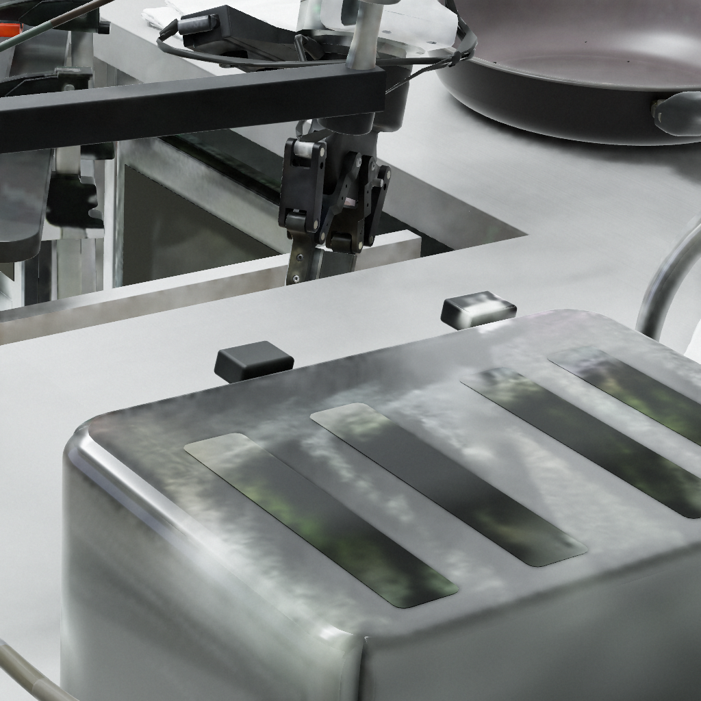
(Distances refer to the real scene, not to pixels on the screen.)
[INFO] direct distance the spot at pixel x=332, y=126–the spot at pixel x=7, y=216: 0.38 m.
[INFO] direct distance the spot at pixel x=161, y=336–the spot at pixel x=433, y=68: 0.24 m.
[INFO] direct distance the spot at pixel x=195, y=53–the spot at pixel x=506, y=114: 0.38 m.
